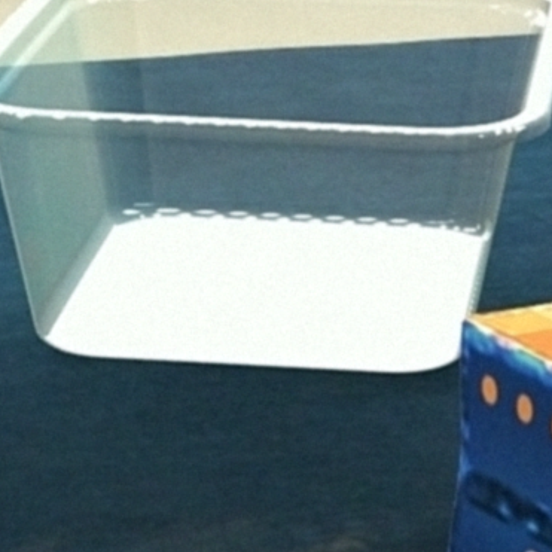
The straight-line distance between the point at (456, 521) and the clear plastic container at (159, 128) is 13.6cm.
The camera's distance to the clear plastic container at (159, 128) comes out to 68.5cm.
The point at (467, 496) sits 57.6cm from the camera.
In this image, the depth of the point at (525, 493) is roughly 56.2cm.
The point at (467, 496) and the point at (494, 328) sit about 2.8cm from each other.
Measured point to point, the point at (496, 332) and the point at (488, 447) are 1.9cm apart.
